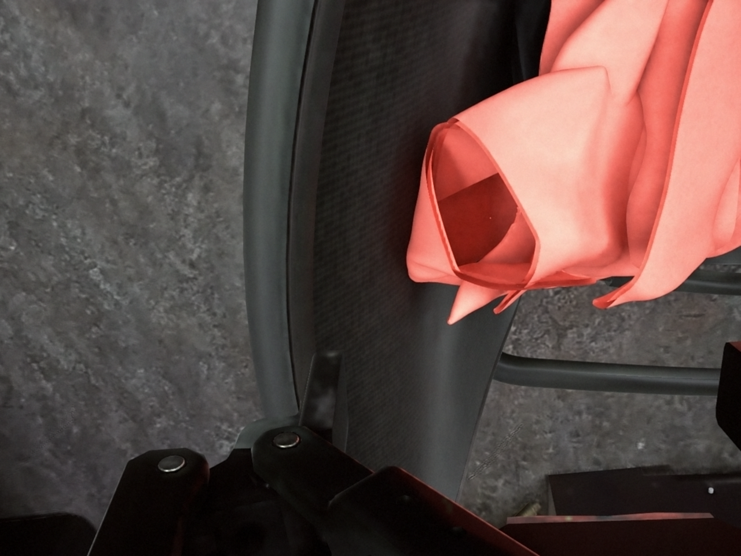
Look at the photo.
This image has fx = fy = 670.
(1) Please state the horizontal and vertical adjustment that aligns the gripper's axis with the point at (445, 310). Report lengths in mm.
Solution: Aligning the claw with the point at (445, 310) in gripper coordinates takes 1 mm to the right and 74 mm down.
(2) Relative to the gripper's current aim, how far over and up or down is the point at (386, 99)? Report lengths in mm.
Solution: Adjust 35 mm to the left and 57 mm up.
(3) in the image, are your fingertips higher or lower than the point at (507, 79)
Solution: The fingertips are lower in the image.
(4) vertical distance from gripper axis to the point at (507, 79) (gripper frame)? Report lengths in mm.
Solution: 57 mm up in the wrist view.
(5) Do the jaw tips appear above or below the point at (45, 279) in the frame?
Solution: In the frame, the jaw tips are below the point at (45, 279).
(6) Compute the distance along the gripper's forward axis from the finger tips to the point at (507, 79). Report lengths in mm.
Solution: It's 290 mm.
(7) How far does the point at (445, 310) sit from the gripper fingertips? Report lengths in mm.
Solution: About 233 mm straight-line.
